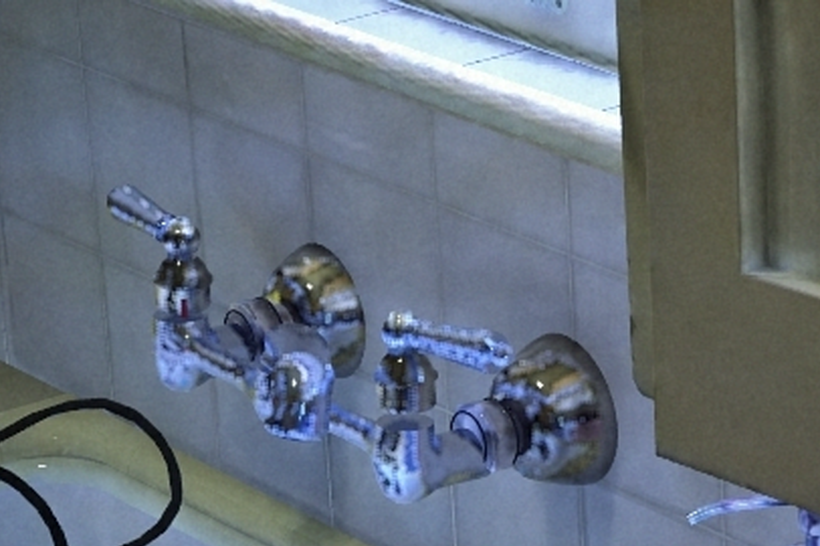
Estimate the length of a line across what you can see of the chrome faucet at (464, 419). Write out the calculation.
Real span ≈ 13.4 cm
Edge pixels: (333, 433), (613, 404)
Apparent span = √((613 - 333)² + (433 - 404)²) = 281 px
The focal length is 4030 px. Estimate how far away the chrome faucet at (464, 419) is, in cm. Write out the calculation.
Depth = focal length × real span / apparent span = 4030 × 13.4 / 281 = 192.2 cm
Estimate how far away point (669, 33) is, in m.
1.23
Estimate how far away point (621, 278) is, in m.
1.87
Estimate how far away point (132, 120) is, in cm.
218.7
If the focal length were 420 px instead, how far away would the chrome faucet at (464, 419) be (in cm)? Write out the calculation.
Depth = focal length × real span / apparent span = 420 × 13.4 / 281 = 20.0 cm
